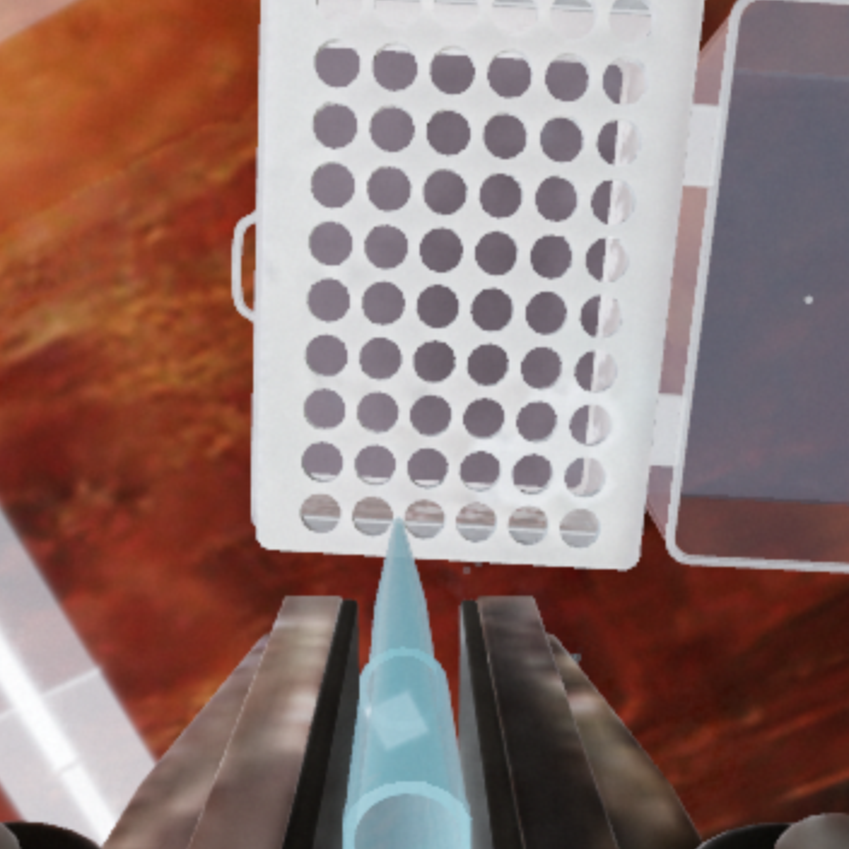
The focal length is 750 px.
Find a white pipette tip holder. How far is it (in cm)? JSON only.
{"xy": [712, 324], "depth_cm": 19.6}
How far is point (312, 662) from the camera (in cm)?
5.5
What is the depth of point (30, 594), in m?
0.214
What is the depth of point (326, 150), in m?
0.137
